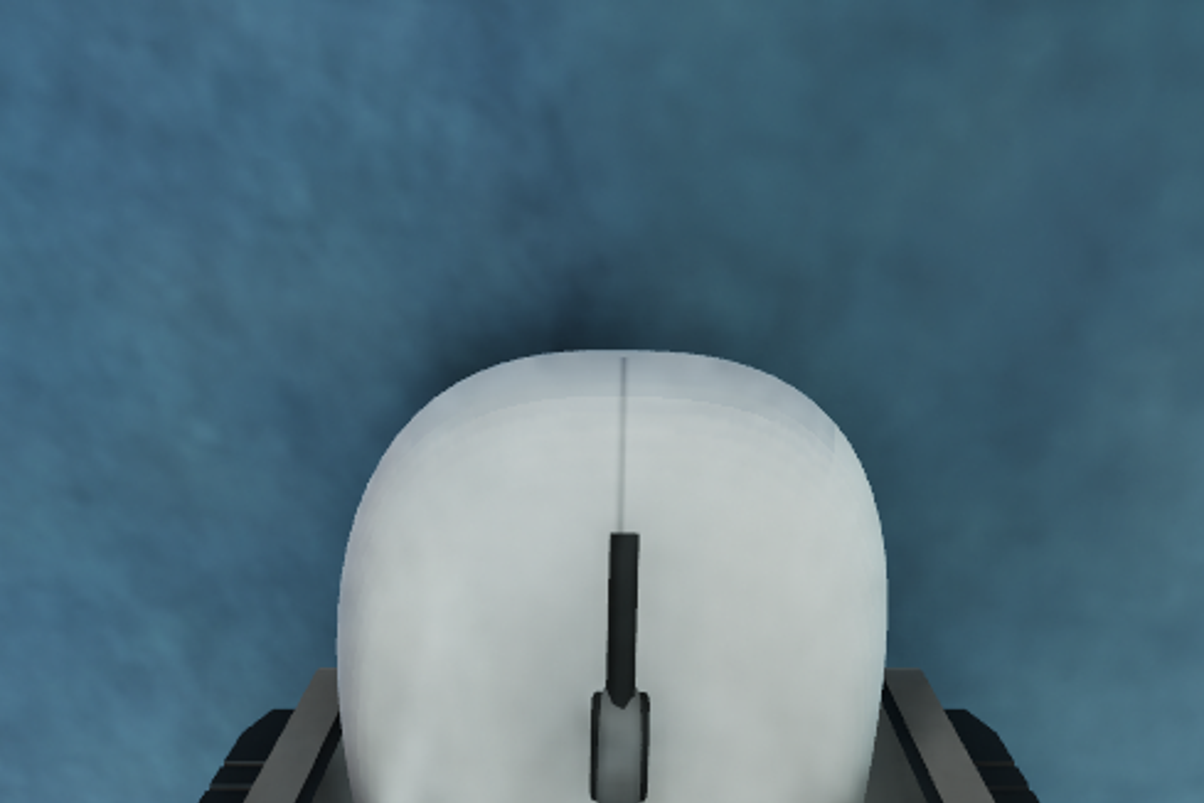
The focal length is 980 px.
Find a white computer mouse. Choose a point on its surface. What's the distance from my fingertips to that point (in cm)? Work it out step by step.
Where the fingertips would meet: at (619, 739), depth ~ 12.4 cm
White computer mouse: at (579, 602), depth ~ 9.4 cm
Forward = object depth - fingertip depth = 9.4 - 12.4 = -3.0 cm
Right of the fingertips ~ -0.4 cm
Down from the fingertips ~ -2.1 cm
Straight-line distance = sqrt(forward**2 + right**2 + down**2) = sqrt((-3.0)**2 + (-0.4)**2 + (-2.1)**2) = 3.7 cm
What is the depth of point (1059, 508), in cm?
14.1
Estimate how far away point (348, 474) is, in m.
0.138
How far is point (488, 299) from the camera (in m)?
0.130
